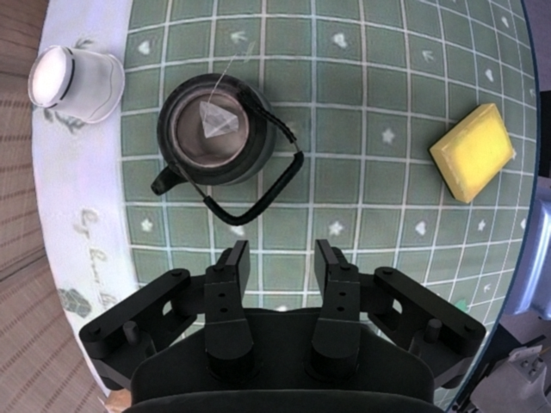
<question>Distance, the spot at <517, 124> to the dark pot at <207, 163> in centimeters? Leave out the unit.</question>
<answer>37.8</answer>
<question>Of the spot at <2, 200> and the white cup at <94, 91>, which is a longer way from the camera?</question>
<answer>spot at <2, 200></answer>
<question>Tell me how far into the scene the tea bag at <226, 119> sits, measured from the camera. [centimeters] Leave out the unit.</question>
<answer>18.6</answer>
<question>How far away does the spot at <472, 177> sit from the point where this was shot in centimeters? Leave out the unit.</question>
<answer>21.5</answer>
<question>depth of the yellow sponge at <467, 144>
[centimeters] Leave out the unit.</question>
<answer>20.7</answer>
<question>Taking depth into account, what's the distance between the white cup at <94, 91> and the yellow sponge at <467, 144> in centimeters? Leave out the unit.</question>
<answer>36.1</answer>
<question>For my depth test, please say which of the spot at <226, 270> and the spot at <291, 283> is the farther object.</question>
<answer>spot at <291, 283></answer>
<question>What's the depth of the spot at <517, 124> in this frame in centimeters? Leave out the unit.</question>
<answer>22.7</answer>
